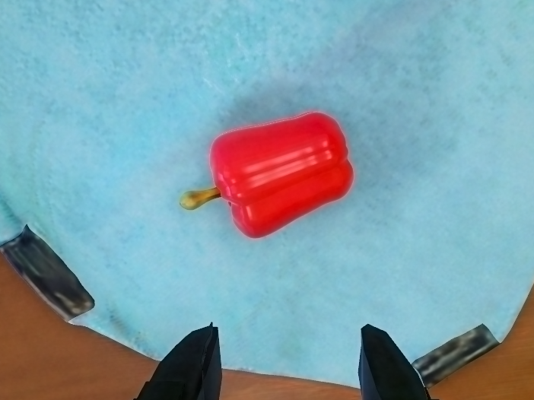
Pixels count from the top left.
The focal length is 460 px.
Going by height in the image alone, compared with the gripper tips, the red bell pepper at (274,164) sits higher.
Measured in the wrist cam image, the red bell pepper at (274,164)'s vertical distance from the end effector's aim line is 2.6 inches up.
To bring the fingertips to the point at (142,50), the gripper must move 2.6 inches to the left, 4.4 inches up and 2.8 inches forward.
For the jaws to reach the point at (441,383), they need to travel 3.5 inches to the right, 2.9 inches down and 3.1 inches forward.
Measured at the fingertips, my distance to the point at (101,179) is 5.1 inches.
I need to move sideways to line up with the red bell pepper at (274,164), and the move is 0.2 inches to the left.
